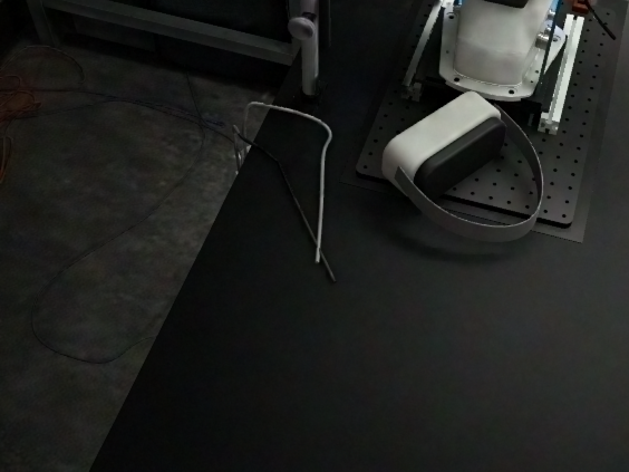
Input: How wide is the headset?
A) 0.20 m
B) 0.11 m
Output: A
